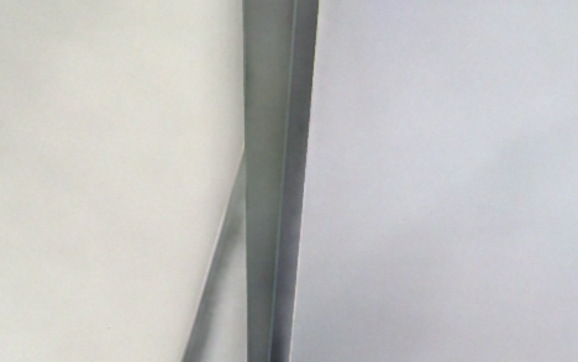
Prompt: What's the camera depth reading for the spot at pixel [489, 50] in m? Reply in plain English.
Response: 0.176 meters.

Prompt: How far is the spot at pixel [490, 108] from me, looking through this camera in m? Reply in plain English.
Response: I'd say 0.181 meters.

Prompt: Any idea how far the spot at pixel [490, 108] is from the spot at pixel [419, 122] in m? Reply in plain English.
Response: I'd say 0.013 meters.

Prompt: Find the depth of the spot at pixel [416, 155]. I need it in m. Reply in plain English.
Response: It's 0.186 meters away.

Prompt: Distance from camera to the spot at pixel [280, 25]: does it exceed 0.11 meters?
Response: Yes

